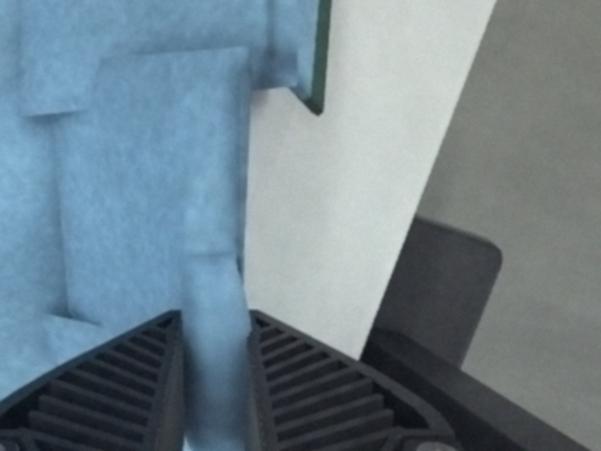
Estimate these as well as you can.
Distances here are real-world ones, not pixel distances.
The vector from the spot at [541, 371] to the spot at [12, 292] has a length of 167cm.
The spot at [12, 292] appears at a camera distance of 15cm.
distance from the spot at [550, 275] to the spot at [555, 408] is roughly 45cm
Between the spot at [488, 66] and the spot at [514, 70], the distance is 8cm.
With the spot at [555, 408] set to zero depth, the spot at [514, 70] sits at -37cm.
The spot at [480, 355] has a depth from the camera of 144cm.
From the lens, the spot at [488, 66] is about 124cm away.
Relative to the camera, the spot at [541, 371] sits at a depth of 158cm.
